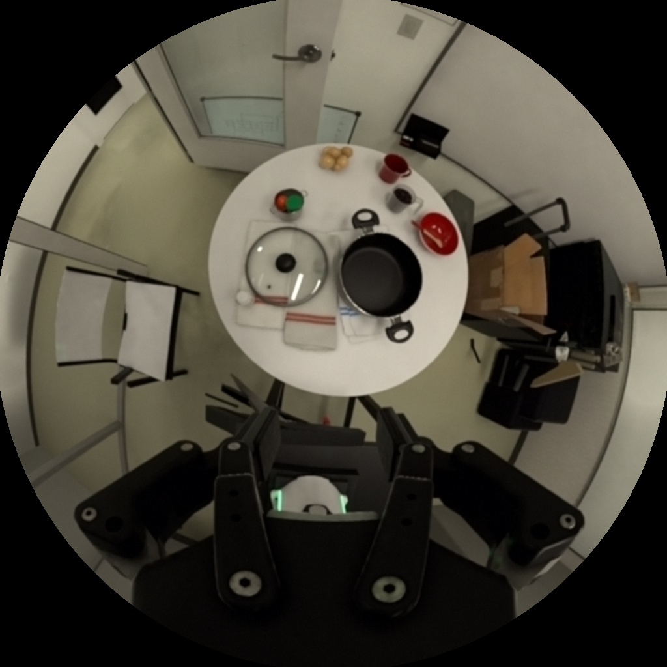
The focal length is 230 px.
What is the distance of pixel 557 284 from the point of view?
1.076 m

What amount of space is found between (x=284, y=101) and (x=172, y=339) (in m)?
1.205

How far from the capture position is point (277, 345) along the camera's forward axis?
0.675 m

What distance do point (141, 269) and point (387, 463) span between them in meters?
1.755

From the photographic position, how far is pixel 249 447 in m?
0.080

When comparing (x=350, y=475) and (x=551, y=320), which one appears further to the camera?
(x=551, y=320)

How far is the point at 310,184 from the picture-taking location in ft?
2.179

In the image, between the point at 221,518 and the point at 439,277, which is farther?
the point at 439,277

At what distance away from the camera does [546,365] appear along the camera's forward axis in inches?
43.50

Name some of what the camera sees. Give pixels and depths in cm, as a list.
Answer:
- black pot (368, 264): 69.2 cm
- chair (156, 321): 88.0 cm
- small steel pot (286, 217): 63.0 cm
- red mug (390, 172): 63.1 cm
- glass lid (283, 283): 63.9 cm
- red striped towel (258, 314): 65.6 cm

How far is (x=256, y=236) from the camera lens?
64.2cm

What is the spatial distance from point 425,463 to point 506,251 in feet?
3.380

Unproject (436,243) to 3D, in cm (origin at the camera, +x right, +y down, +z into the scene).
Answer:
(35.9, -31.3, 71.4)

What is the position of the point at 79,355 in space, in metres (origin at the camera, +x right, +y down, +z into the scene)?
(-1.140, 0.098, 0.593)

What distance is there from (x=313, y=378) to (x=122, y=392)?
1606 millimetres

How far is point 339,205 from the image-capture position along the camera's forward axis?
0.682 meters

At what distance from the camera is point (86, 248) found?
619mm

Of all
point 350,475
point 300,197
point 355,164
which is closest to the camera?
point 350,475
